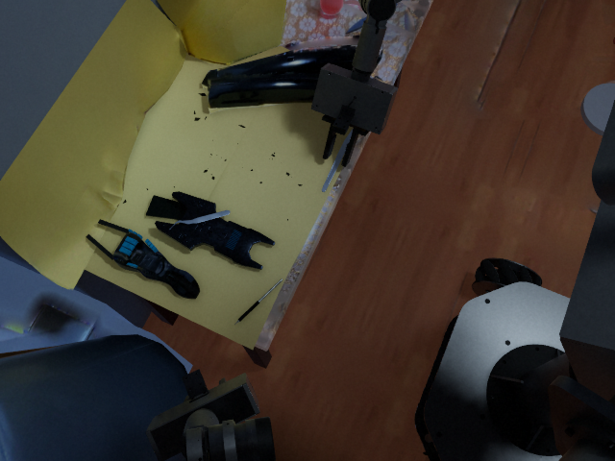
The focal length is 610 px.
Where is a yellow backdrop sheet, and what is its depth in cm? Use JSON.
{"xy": [137, 46], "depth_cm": 122.0}
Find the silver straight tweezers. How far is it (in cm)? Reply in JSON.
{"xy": [327, 181], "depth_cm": 122.6}
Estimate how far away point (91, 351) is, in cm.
120.5
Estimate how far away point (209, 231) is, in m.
1.17
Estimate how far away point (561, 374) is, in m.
1.13
